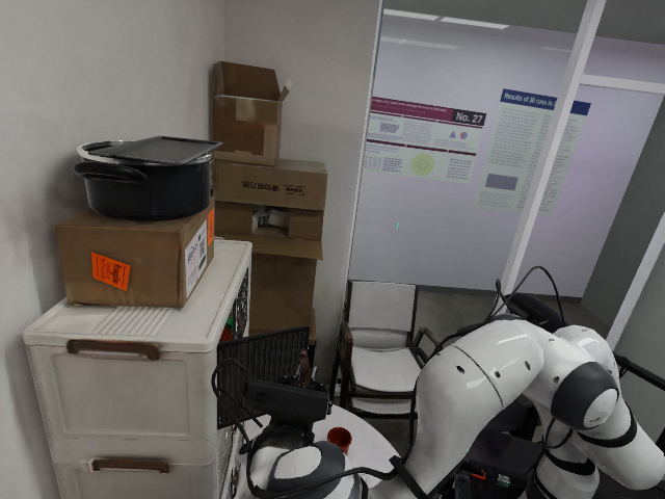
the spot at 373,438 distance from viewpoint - 1.45 m
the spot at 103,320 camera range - 0.64 m
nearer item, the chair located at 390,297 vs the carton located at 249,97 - the carton
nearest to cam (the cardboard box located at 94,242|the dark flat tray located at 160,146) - the cardboard box
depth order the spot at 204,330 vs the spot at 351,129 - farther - the spot at 351,129
